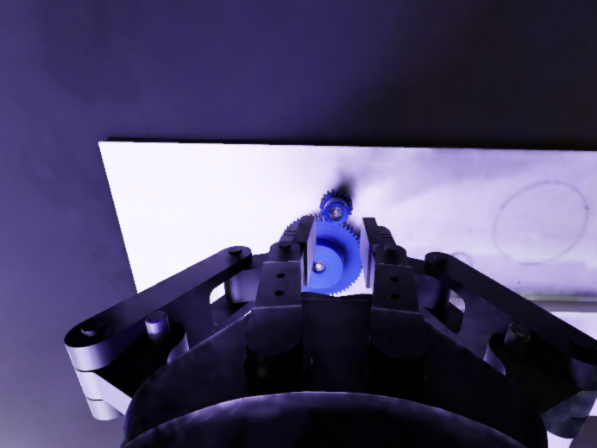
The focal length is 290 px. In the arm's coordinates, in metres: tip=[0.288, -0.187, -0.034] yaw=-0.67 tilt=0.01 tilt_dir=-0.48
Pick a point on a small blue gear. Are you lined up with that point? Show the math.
Small blue gear: pixel (341, 200)
Spot straight below the gripper: (338, 219)
Offset right in the picture ≈ 0.001 m
Offset up in the picture ≈ 0.011 m
Picture right, in the arm's axes = (cos(yaw), sin(yaw)) = (cos(-0.67), sin(-0.67)) = (0.784, -0.621)
Picture up, in the arm's axes = (-sin(yaw), cos(yaw)) = (0.621, 0.784)
Move = offset right * picture right + offset up * picture up = 0.001 * (0.784, -0.621) + 0.011 * (0.621, 0.784) = (0.008, 0.008) m
New position = tip + move = (0.288, -0.187) + (0.008, 0.008) = (0.296, -0.179) m
Length of the move = sqrt(0.008^2 + 0.008^2) = 0.011 m
Lined up (within 0.02 m)? 0.011 < 0.02, so yes
